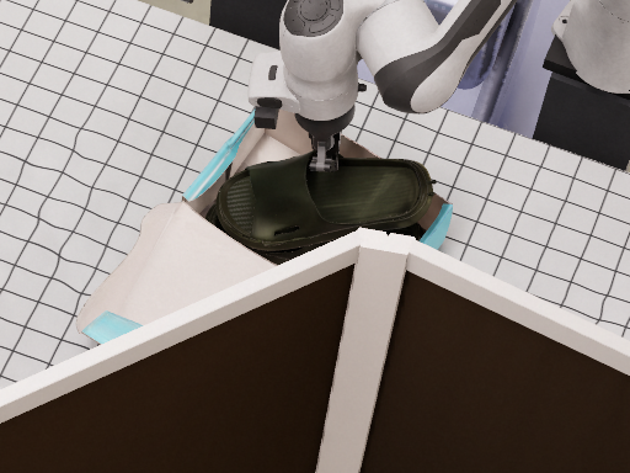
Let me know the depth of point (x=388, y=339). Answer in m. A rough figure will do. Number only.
2.1
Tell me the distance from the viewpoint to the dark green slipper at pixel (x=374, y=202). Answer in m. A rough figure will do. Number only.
3.0
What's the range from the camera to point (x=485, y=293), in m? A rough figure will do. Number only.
2.0
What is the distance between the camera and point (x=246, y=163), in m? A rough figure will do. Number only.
3.1
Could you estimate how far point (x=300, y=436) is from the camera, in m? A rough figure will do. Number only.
2.3
